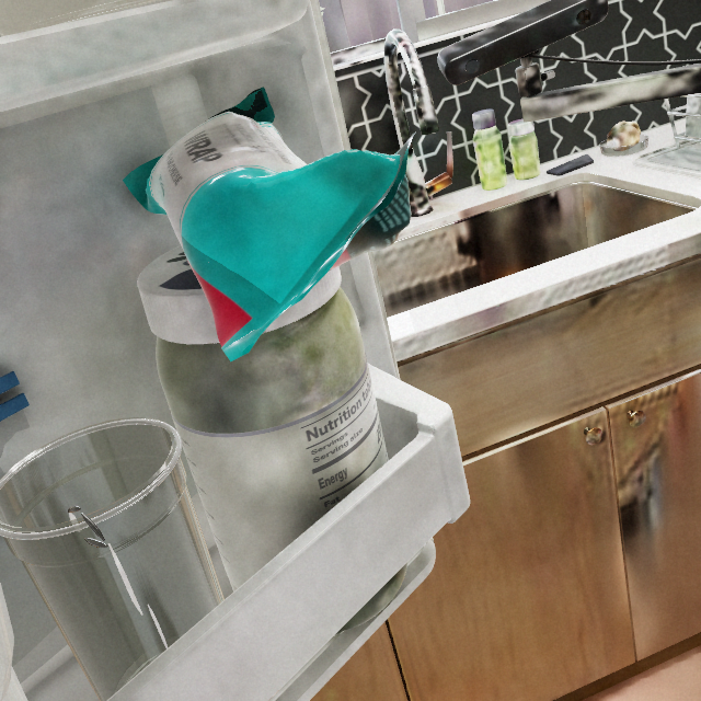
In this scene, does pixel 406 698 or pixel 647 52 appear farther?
pixel 647 52

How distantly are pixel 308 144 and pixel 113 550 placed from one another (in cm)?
19.1

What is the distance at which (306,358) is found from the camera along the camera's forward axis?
0.28 metres

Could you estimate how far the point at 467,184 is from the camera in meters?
1.83

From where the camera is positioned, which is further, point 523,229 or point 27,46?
point 523,229

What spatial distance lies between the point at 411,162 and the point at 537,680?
107.0 cm

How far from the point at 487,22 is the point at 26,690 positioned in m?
1.74

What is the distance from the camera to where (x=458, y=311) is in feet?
3.95

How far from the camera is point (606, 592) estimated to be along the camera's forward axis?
4.868 feet

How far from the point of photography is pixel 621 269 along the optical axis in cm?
124.3

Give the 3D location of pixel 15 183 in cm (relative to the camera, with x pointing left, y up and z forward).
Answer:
(13.1, 6.6, 30.9)

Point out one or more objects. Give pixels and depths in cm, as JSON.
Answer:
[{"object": "green bottle", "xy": [491, 174], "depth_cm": 174.7}]

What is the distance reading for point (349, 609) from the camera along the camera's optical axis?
0.30 m

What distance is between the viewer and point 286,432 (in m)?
0.28

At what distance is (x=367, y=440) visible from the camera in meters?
0.31

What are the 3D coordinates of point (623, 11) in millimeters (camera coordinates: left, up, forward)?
(-623, 773, 1799)

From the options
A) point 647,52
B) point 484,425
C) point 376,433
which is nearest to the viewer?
point 376,433

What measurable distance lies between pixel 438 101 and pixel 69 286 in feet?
5.04
